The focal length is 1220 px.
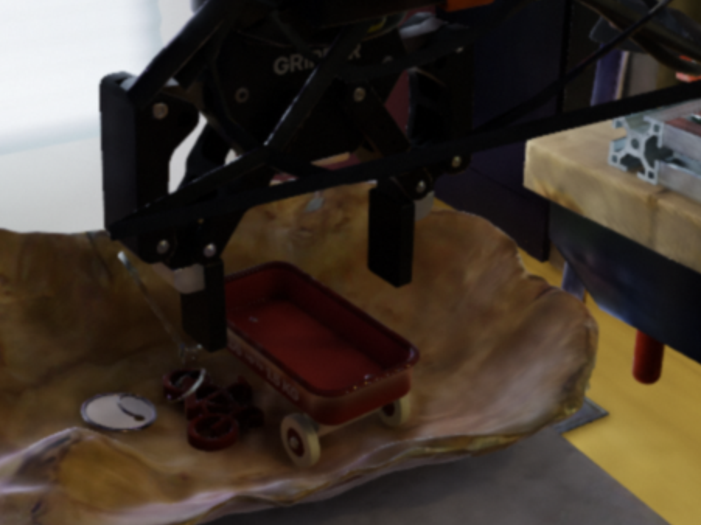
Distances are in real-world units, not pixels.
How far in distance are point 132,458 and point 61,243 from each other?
5.75 inches

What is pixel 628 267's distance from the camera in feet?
2.333

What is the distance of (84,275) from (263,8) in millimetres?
261

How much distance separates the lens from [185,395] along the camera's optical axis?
500 mm

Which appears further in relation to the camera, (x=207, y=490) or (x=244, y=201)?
(x=207, y=490)

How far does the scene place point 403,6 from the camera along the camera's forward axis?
32.3 centimetres

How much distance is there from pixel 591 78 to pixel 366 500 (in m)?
1.676

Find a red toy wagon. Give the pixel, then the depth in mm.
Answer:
[325, 350], 495 mm

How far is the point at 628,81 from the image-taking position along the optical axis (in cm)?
197.3

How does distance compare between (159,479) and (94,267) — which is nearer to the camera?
(159,479)

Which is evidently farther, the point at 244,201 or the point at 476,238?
the point at 476,238

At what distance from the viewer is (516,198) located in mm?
2283

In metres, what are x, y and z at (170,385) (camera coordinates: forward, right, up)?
(0.512, -0.075, -0.052)

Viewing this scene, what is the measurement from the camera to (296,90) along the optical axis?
0.413 meters

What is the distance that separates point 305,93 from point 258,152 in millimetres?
20

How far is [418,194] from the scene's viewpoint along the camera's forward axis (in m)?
0.471

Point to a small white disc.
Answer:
[104, 412]

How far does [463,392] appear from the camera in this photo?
502mm

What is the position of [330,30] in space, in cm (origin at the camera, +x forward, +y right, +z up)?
(32.9, -0.5, 6.3)

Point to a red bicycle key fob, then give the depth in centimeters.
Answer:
(196, 389), 51.1 centimeters
